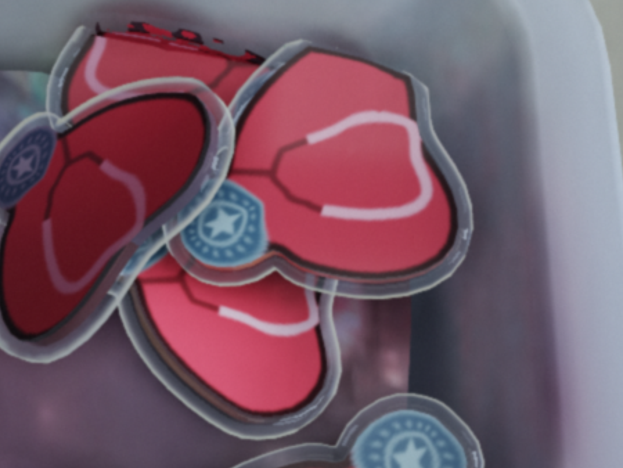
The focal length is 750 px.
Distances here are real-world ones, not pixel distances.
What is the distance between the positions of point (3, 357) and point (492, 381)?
0.088 m

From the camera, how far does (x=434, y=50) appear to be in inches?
6.27

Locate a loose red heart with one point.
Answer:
[308,125]

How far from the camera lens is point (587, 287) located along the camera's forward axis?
0.120 meters

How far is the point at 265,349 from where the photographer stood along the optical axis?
0.146 metres

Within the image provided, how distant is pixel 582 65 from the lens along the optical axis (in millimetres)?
134

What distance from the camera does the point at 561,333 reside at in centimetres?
11.8

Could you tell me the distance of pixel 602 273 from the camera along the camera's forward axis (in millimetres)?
120

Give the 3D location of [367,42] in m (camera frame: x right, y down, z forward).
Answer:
(0.012, -0.042, 0.165)

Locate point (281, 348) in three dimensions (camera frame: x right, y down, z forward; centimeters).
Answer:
(-0.6, 2.2, 14.7)

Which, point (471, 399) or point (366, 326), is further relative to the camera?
point (366, 326)

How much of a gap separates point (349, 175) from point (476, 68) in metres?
0.037

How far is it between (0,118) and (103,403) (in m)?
0.069

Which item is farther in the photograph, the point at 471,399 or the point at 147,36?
the point at 147,36

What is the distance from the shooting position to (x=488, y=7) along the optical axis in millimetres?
144

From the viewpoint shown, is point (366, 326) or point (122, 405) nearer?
point (122, 405)

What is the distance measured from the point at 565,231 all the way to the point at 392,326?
4.8cm

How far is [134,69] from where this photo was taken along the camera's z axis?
0.535 ft
